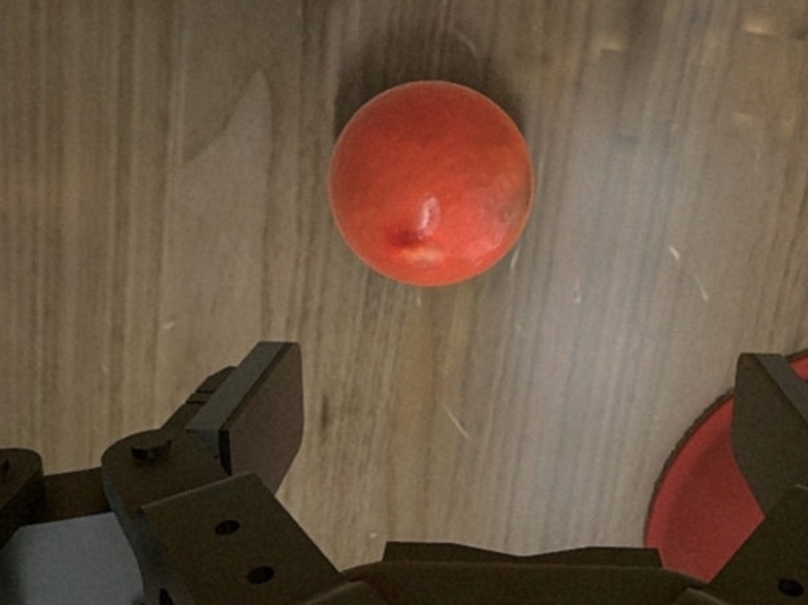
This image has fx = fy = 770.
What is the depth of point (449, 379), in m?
0.27
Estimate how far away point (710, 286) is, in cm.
26.0
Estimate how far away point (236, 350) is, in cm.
26.7
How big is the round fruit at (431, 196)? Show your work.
Physical span: about 5.7 cm
Edges: (431, 80), (431, 285)
Span in the image = 285 - 80 = 205 px
